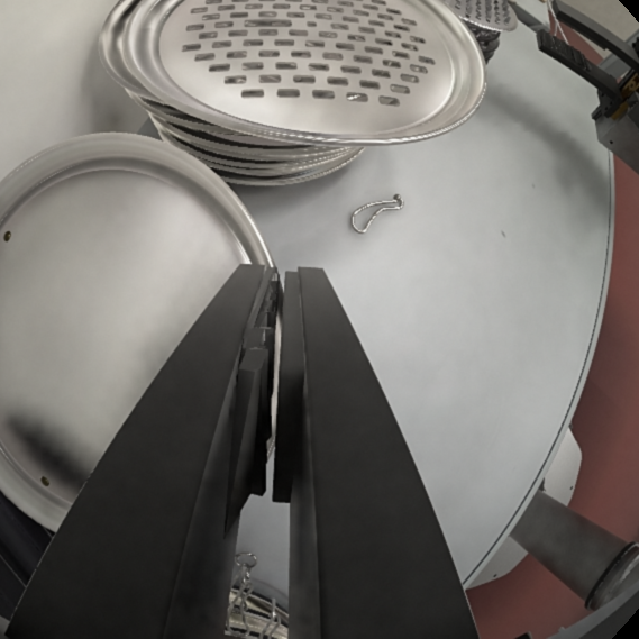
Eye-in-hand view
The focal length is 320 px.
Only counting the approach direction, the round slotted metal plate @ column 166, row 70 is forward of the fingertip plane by 41 millimeters.
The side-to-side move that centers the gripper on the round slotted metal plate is 44 millimeters left.
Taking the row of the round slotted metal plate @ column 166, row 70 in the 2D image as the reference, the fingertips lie below it.
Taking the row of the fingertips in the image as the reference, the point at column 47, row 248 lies above it.
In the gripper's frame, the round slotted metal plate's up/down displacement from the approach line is 84 millimeters up.
